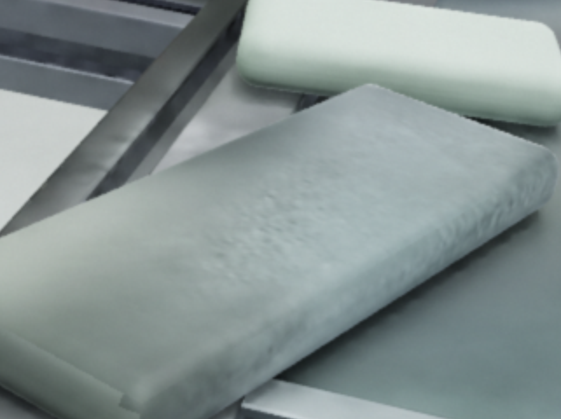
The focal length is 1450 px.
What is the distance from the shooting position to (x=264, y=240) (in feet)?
0.856

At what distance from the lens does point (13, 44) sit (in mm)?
424

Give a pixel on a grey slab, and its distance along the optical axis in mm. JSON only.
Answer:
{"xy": [315, 224], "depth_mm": 269}

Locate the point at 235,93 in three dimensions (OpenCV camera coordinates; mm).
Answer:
(-11, -29, 360)

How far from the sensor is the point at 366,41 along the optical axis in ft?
1.188

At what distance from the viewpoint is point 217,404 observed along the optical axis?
0.749ft

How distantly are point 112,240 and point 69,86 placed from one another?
169 millimetres

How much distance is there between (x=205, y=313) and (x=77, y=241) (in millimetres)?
31

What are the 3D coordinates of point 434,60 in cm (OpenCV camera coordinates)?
(3.8, -3.6, 35.7)

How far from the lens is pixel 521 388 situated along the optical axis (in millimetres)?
256

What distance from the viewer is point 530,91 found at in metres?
0.356

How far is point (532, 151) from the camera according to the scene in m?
0.312

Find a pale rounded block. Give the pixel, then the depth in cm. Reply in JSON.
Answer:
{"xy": [441, 74], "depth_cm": 35.6}

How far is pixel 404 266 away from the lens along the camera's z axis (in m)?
0.267
